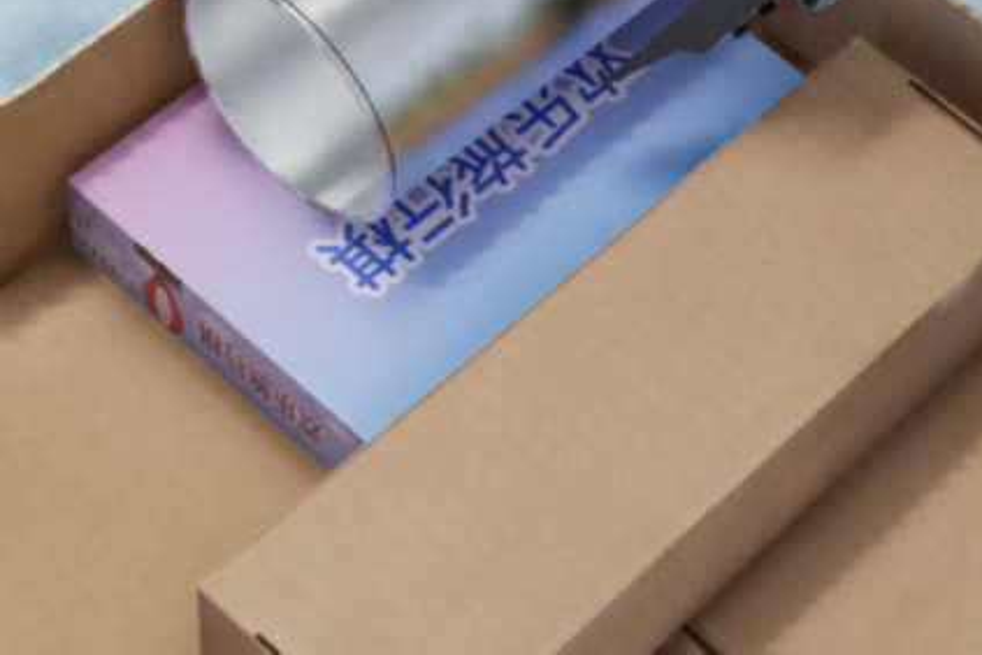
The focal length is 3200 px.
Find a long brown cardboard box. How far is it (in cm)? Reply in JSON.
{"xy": [574, 523], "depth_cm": 82.7}
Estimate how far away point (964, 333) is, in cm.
92.4
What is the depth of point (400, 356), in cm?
88.5
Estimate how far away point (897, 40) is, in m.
0.966
